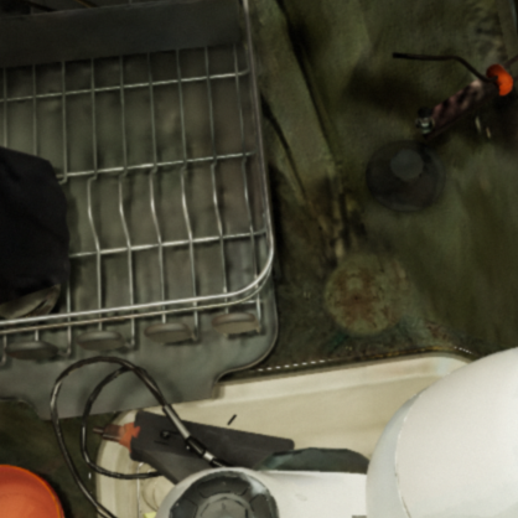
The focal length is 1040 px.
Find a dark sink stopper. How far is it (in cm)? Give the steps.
Pixel: (418, 180)
Edges: (365, 175), (445, 175)
Size in the image = 445 - 365 = 80 px
Actual size ≈ 8.5 cm
Distance = focal length * actual size / size in the image = 1040 * 8.5 / 80 = 110.5 cm
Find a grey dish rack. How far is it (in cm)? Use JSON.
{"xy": [153, 332], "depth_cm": 90.1}
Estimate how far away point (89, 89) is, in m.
1.09
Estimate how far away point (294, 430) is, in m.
1.17
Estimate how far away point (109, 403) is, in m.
0.99
